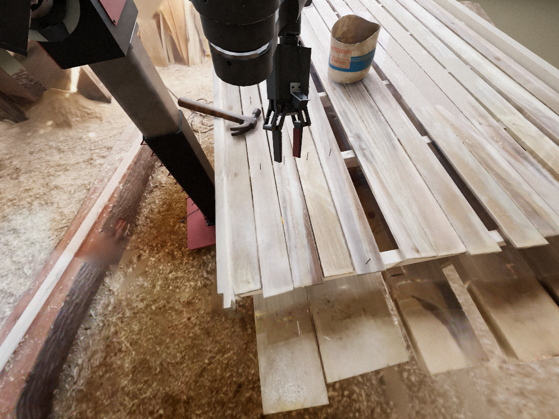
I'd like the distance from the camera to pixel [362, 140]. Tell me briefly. Around 27.3 inches.
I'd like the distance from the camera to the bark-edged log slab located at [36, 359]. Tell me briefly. Around 41.5 inches.
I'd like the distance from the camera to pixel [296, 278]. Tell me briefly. Around 19.7 inches.
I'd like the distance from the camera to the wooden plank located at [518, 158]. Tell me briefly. Around 24.1 inches.
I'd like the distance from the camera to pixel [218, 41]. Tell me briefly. Around 7.8 inches.
